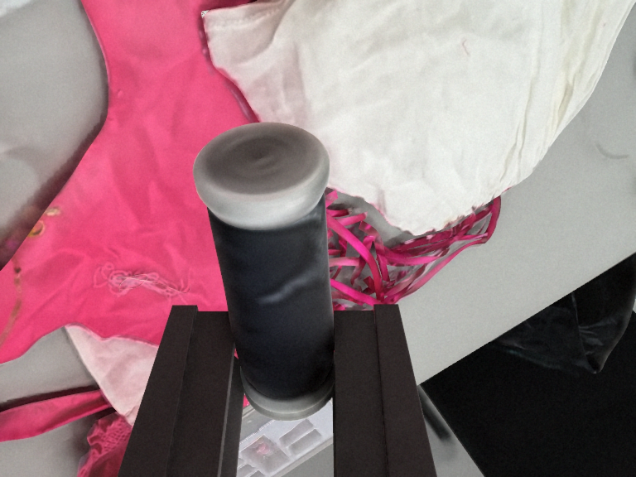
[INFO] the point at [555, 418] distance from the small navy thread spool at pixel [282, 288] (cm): 86.7
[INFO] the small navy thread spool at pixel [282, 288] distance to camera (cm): 9.1
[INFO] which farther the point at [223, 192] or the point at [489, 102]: point at [489, 102]
